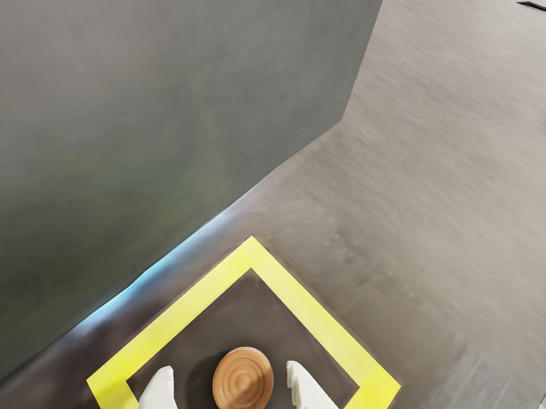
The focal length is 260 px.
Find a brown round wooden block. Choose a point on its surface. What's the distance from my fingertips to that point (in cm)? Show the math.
Where the fingertips would meet: pixel (260, 364), depth ≈ 14.1 cm
Brown round wooden block: pixel (240, 378), depth ≈ 13.9 cm
Forward = object depth − fingertip depth = 13.9 − 14.1 = -0.2 cm
Right of the fingertips ≈ -1.1 cm
Down from the fingertips ≈ 0.6 cm
Total distance = √(forward² + right² + down²) = √((-0.2)² + (-1.1)² + 0.6²) = 1.3 cm
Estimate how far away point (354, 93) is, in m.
0.256
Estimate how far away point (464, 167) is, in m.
0.219
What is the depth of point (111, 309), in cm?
17.1
